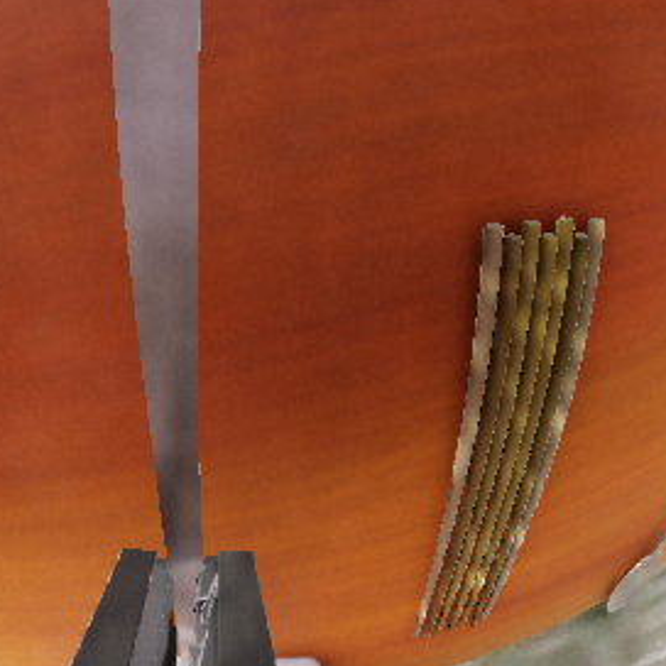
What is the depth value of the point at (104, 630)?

6.2 centimeters.

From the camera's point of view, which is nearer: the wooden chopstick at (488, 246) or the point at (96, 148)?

The point at (96, 148).

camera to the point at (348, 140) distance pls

13.2 centimeters.

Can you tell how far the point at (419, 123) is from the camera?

13.4 centimeters.

